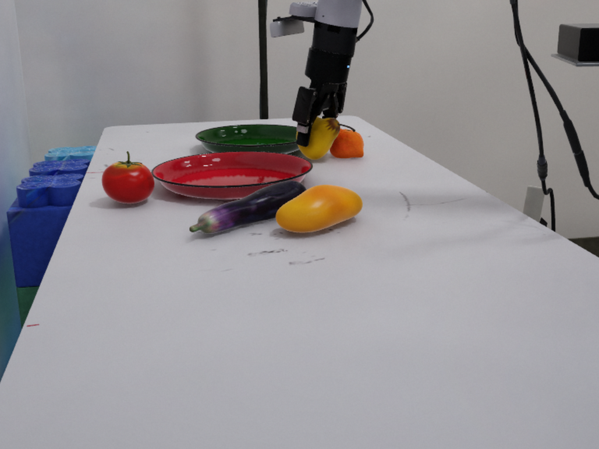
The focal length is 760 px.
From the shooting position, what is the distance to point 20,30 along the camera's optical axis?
79.74 inches

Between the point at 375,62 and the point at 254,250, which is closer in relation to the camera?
the point at 254,250

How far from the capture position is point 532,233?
36.25 inches

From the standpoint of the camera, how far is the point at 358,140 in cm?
134.7

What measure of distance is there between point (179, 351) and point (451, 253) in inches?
14.22

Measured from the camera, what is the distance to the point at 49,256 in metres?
1.482

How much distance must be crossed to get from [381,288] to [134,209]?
438 mm

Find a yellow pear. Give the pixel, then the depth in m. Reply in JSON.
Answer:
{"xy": [317, 142], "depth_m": 1.313}

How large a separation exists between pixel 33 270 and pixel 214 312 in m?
0.904

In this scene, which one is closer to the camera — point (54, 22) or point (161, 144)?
point (161, 144)

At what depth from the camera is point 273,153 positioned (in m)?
1.274

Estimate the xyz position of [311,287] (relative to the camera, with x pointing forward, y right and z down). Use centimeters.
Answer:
(75.9, 1.2, 6.3)

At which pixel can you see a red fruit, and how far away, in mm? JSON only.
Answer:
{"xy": [135, 186], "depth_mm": 1048}

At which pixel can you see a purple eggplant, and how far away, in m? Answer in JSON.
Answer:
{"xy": [224, 220], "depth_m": 0.928}

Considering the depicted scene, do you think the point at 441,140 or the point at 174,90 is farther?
the point at 441,140

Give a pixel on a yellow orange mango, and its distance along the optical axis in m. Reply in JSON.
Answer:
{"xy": [303, 210], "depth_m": 0.912}

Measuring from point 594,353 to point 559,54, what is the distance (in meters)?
1.185

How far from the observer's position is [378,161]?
4.349 ft

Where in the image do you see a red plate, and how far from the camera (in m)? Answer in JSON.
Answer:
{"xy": [200, 172], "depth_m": 1.249}

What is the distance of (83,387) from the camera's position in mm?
566

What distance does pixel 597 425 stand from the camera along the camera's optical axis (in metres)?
0.514

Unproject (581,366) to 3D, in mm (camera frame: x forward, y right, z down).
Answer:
(594, 219, 110)
